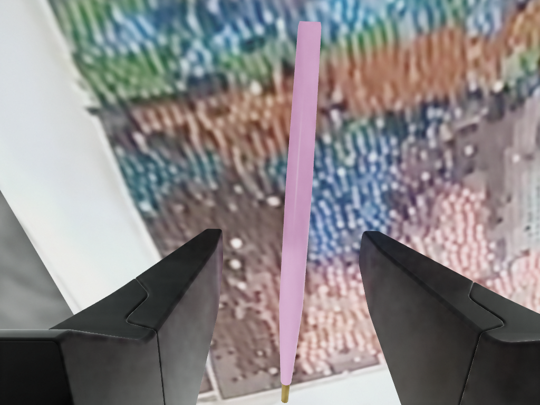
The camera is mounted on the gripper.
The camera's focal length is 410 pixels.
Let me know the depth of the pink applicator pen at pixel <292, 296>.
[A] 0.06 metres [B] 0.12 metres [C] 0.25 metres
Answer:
[B] 0.12 metres
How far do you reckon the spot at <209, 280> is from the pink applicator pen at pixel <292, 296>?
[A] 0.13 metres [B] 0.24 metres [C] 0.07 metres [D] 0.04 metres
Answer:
[D] 0.04 metres
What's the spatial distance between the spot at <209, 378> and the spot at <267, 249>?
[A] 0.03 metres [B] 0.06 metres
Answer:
[B] 0.06 metres
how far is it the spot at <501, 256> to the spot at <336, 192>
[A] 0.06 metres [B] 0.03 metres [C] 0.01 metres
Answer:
[A] 0.06 metres
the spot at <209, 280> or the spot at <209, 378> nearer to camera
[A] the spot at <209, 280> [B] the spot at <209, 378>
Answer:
[A] the spot at <209, 280>
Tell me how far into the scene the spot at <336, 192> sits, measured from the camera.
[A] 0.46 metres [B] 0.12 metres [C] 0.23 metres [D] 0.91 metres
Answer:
[B] 0.12 metres
